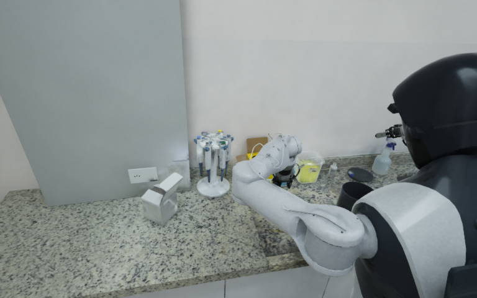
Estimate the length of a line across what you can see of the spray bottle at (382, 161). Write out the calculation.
True size ~ 16.0 cm
Edges: (377, 174), (388, 149)
Size in pixels = sqrt((388 - 377)**2 + (174 - 149)**2) = 27 px
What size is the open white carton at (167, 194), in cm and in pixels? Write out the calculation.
True size ~ 21.7 cm
Edges: (145, 217), (180, 182)
Size in pixels = sqrt((180 - 145)**2 + (217 - 182)**2) = 49 px
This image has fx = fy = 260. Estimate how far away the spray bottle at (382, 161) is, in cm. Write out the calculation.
Distance from the camera = focal length * true size / size in pixels = 260 * 16.0 / 27 = 154.1 cm
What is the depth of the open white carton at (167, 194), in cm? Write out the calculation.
Distance from the camera = focal length * true size / size in pixels = 260 * 21.7 / 49 = 115.1 cm
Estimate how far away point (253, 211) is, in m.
1.20
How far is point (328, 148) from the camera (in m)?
1.48
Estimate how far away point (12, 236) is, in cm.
99.3
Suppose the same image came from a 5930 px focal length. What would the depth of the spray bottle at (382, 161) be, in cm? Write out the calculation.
Distance from the camera = focal length * true size / size in pixels = 5930 * 16.0 / 27 = 3514.1 cm
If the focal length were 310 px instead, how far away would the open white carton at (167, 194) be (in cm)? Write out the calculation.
Distance from the camera = focal length * true size / size in pixels = 310 * 21.7 / 49 = 137.3 cm
